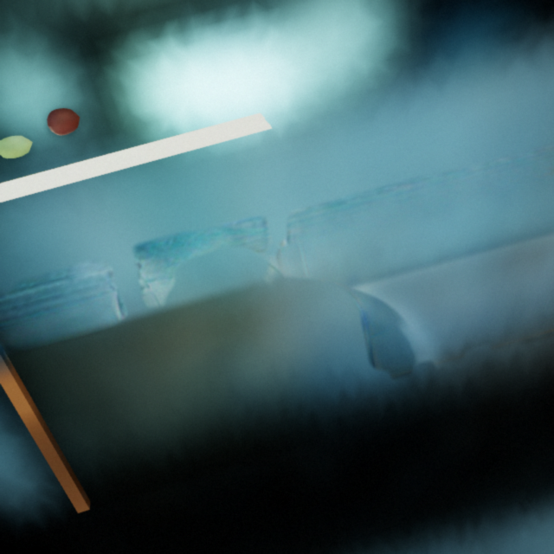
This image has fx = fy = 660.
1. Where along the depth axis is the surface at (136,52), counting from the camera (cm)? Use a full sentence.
The scene depth at the surface at (136,52) is 63.8 cm.
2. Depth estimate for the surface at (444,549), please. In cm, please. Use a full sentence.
Measured from the camera, the surface at (444,549) is 117.1 cm away.
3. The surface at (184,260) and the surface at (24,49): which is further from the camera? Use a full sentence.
Given the surface at (184,260) and the surface at (24,49), the farther one from the lens is the surface at (184,260).
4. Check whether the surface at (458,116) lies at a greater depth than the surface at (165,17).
yes
